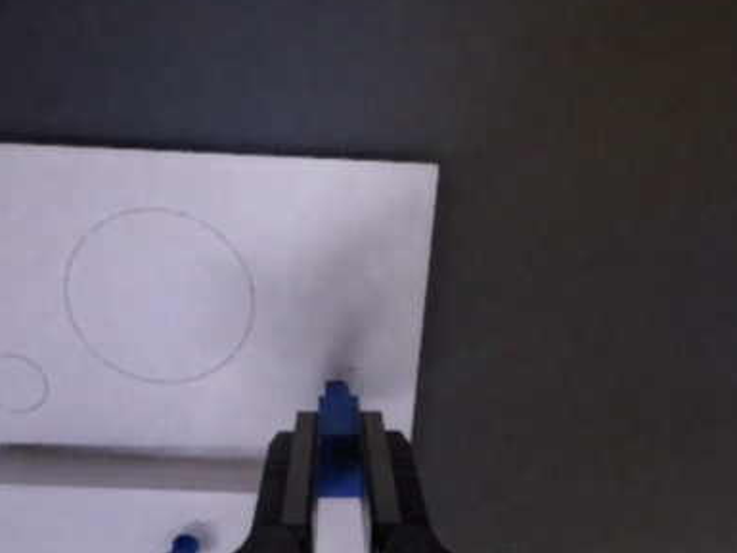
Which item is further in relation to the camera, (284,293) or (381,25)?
(284,293)

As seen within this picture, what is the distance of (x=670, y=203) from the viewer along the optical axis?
15.1 cm

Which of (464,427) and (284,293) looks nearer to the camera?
(284,293)

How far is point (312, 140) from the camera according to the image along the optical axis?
13.2cm

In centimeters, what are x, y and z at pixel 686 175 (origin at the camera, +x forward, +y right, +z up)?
(14.7, 10.3, 3.6)

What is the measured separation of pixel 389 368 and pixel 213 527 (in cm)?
8.1

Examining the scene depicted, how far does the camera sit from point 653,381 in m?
0.178

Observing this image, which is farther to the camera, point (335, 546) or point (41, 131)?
point (335, 546)

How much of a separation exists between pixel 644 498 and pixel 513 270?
0.371ft

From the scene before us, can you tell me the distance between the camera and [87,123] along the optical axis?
0.123 metres

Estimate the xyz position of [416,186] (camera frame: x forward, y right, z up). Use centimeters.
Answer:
(13.4, 1.4, 3.0)

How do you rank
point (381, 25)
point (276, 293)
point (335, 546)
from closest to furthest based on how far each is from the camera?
point (381, 25)
point (276, 293)
point (335, 546)

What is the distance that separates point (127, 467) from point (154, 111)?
4.88 inches

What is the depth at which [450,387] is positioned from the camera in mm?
171

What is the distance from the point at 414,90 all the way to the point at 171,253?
0.307 feet

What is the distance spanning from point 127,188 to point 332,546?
14.0 cm

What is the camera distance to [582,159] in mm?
142

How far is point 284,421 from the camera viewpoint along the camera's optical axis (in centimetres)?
16.3

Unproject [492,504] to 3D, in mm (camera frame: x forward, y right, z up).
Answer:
(194, 47, -86)

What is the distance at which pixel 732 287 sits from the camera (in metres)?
0.165

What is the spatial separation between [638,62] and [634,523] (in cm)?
17.8

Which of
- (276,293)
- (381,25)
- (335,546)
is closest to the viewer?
(381,25)

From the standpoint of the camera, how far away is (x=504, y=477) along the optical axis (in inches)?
7.45
